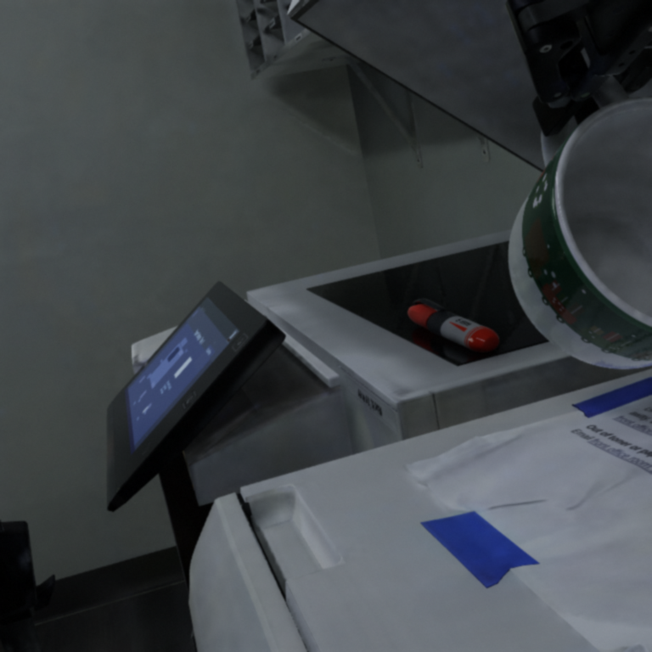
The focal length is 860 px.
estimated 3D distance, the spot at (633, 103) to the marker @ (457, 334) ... 23 cm
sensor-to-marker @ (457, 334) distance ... 60 cm
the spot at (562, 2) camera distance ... 35 cm
